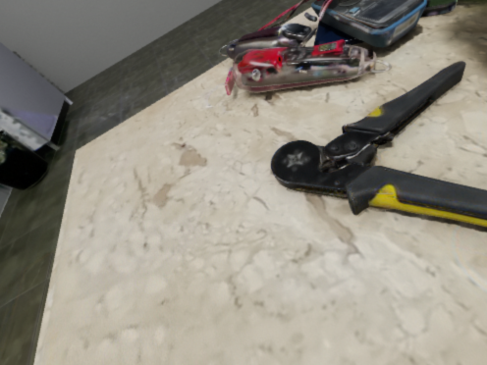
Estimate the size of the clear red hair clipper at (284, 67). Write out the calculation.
Physical size ~ 16.8 cm
Edges: (227, 73), (376, 58)
Size in the image = sqrt((376 - 227)**2 + (73 - 58)**2) = 150 px
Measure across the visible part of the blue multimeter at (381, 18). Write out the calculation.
Physical size ~ 9.8 cm
Edges: (327, 9), (417, 24)
Size in the image = sqrt((417 - 327)**2 + (24 - 9)**2) = 91 px
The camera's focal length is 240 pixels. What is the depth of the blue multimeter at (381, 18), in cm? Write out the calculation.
Distance = focal length * physical size / size in the image = 240 * 9.8 / 91 = 25.8 cm
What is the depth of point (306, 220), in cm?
17.3
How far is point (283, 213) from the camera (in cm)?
18.3
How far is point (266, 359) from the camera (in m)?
0.13
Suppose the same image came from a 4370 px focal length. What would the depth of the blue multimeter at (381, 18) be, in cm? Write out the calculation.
Distance = focal length * physical size / size in the image = 4370 * 9.8 / 91 = 470.6 cm
